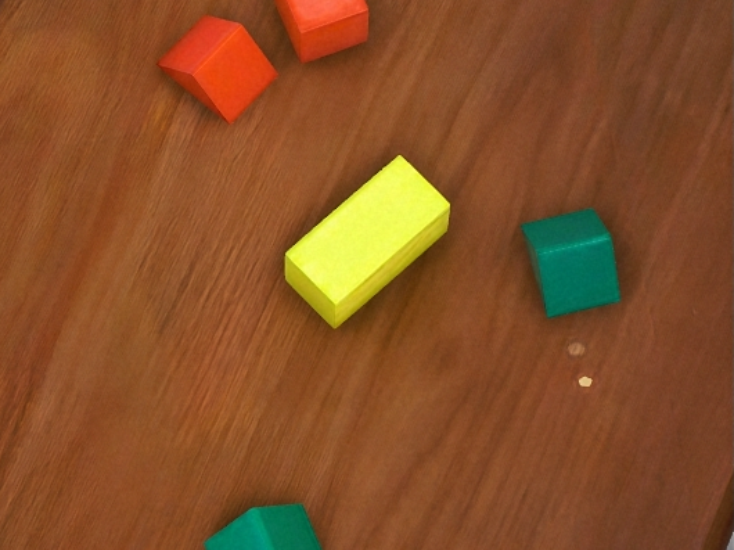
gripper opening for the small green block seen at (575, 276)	0.03 m
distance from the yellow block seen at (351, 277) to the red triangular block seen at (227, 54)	0.11 m
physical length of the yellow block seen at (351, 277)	0.07 m
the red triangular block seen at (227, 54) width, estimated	0.04 m
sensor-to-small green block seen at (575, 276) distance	1.24 m
